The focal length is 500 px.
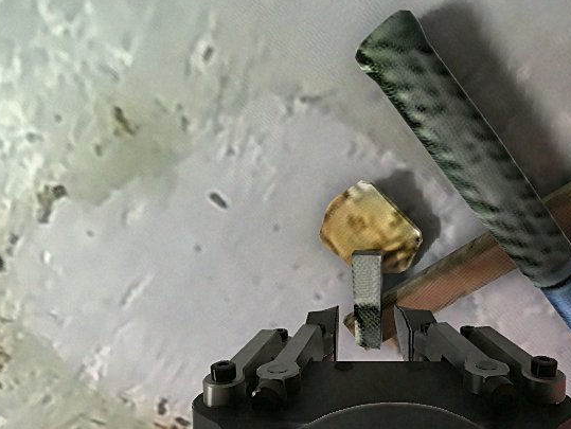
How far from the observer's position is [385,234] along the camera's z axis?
0.251 meters

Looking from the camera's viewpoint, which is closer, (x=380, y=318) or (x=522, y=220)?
(x=522, y=220)

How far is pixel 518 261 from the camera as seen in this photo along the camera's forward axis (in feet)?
0.716

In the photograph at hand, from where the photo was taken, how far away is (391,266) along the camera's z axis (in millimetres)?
261

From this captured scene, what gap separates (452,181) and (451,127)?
26mm

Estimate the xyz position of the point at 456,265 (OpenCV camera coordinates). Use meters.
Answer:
(0.089, 0.026, 0.247)

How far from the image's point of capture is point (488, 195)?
0.210 metres

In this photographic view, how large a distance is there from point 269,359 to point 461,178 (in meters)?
0.121

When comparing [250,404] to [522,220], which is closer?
[250,404]

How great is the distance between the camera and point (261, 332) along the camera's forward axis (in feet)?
0.497

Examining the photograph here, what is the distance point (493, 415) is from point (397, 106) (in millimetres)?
144

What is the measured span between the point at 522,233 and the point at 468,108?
0.061 metres

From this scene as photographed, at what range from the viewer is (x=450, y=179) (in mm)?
218

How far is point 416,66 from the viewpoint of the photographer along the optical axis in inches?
8.00

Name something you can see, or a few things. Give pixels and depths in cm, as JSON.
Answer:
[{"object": "yellow scrap", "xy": [363, 211], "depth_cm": 24.7}]

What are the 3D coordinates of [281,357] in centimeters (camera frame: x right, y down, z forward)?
(-0.1, 3.8, 13.0)

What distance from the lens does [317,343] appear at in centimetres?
15.1

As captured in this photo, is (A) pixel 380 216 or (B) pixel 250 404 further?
(A) pixel 380 216
